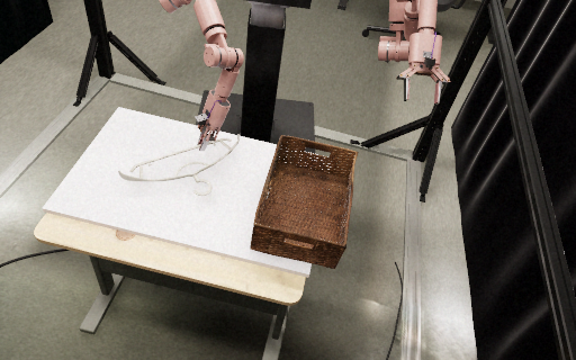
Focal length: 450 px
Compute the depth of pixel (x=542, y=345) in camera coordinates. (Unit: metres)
Approximately 1.41 m
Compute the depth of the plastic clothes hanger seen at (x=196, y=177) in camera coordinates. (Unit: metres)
Approximately 1.40 m
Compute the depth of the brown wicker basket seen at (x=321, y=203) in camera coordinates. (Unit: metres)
Approximately 1.44 m
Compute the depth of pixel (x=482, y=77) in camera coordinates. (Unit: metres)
Approximately 2.48 m
